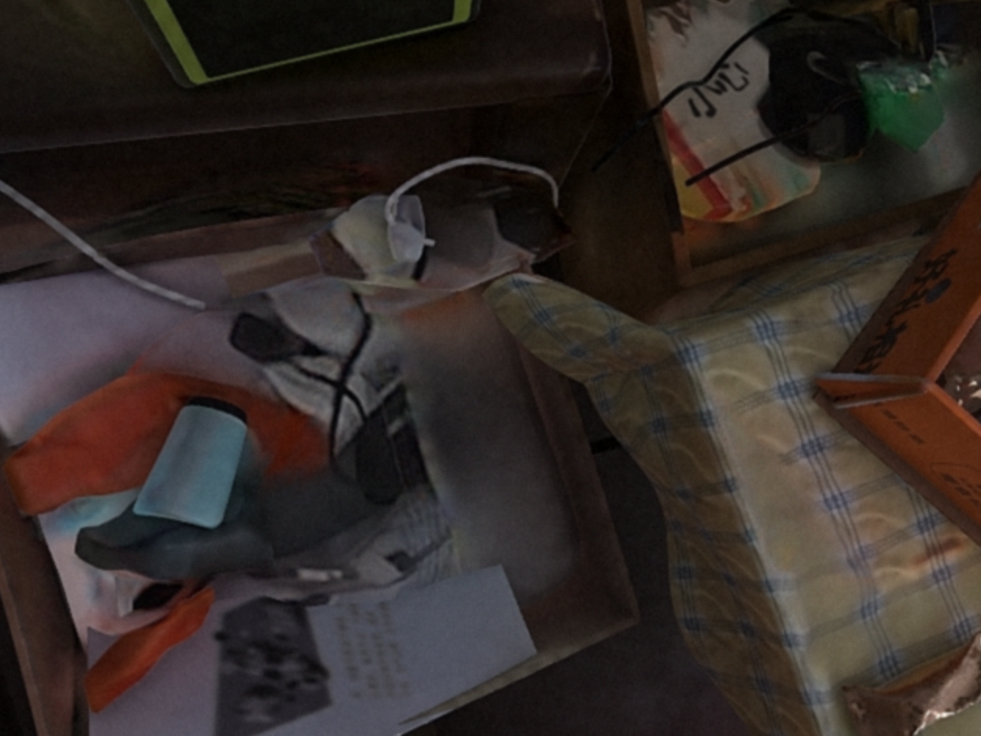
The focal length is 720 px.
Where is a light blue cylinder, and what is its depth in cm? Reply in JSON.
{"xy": [164, 435], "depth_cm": 45.9}
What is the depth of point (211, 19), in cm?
30.4
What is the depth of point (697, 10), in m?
0.535
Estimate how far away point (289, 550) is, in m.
0.481
